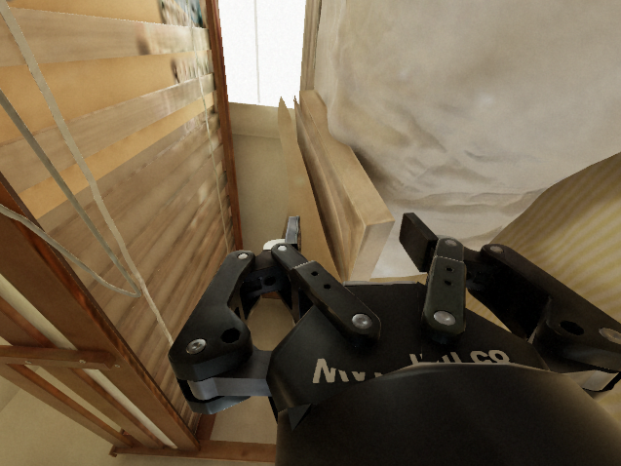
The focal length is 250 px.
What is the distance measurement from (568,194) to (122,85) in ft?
2.742

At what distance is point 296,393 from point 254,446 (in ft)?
5.384

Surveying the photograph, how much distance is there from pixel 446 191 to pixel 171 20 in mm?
1008

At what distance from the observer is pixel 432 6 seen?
0.111 m

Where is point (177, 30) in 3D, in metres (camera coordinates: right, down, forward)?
(-0.421, -0.642, 0.780)

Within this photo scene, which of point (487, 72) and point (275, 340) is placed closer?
point (487, 72)

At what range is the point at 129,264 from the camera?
65.1 cm

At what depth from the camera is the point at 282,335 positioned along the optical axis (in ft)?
6.152

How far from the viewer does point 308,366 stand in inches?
2.72

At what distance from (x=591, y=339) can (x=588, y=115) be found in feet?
0.350

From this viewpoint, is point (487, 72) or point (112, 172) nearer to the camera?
point (487, 72)

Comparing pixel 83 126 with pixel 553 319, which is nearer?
pixel 553 319

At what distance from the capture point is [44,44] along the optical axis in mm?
403

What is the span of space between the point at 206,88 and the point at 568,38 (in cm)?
119.6

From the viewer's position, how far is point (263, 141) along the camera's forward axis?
1324 mm

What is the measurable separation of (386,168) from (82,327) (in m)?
0.675

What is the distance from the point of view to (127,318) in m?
0.666

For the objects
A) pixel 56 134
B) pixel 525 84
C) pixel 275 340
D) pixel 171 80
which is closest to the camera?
pixel 525 84

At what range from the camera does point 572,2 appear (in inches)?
3.44

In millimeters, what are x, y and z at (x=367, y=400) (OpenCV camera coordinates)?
(10, 29, 42)

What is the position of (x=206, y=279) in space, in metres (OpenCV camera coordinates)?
(-0.519, 0.230, 1.224)

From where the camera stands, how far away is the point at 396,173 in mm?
191

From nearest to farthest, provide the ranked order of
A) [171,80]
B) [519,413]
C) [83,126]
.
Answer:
[519,413], [83,126], [171,80]
